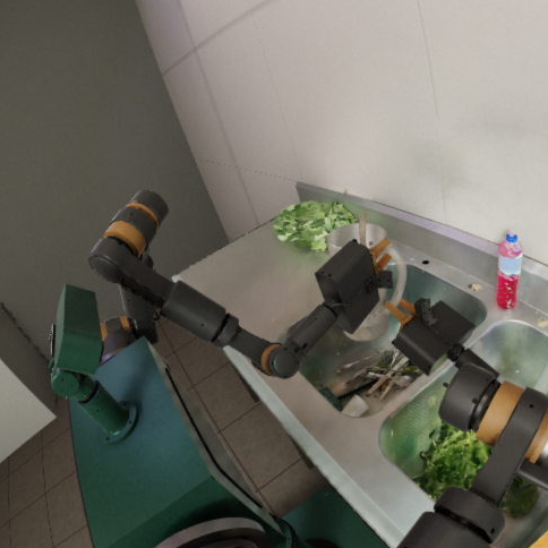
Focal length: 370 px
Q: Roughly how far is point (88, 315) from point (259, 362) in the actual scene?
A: 29.9cm
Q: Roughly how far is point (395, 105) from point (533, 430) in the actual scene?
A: 93.7cm
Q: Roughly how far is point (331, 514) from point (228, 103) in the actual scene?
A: 203.3cm
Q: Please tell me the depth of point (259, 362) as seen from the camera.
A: 58.0cm
